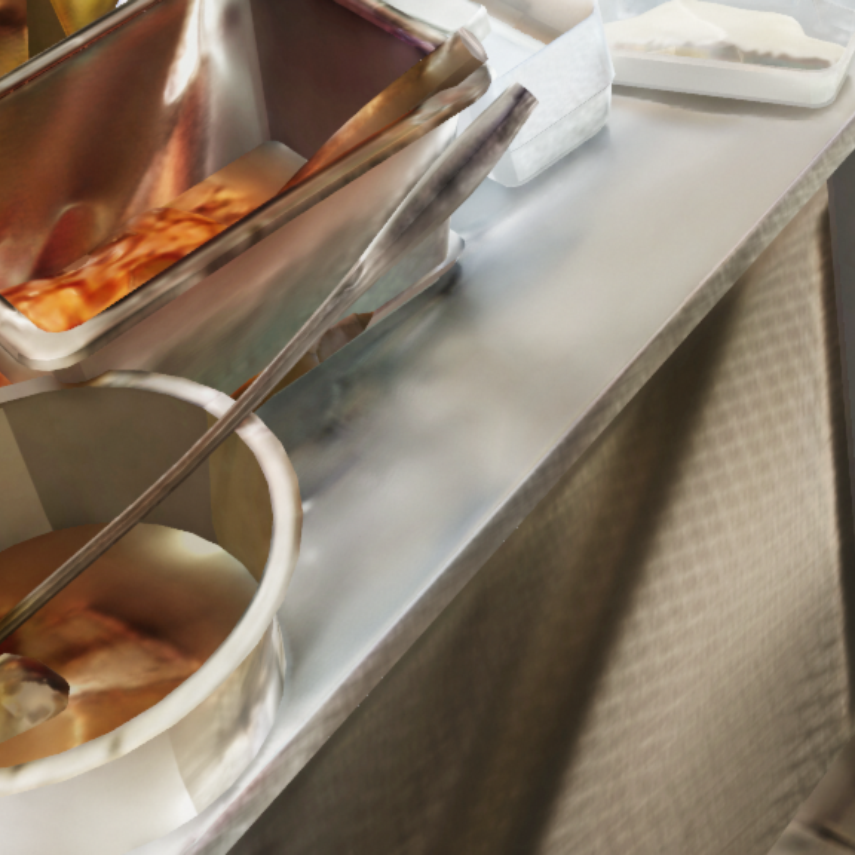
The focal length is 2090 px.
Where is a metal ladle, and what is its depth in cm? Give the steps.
Pixel: (454, 169)
Endpoints: (46, 603), (532, 94)
Size in the image = √((532 - 46)² + (603 - 94)²) = 704 px
Real size ≈ 36.5 cm
Depth = focal length × real size / size in the image = 2090 × 36.5 / 704 = 108.4 cm
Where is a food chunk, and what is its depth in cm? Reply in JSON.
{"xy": [12, 710], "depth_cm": 107.5}
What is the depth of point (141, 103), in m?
1.355
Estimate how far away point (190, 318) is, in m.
1.165
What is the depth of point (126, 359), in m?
1.149
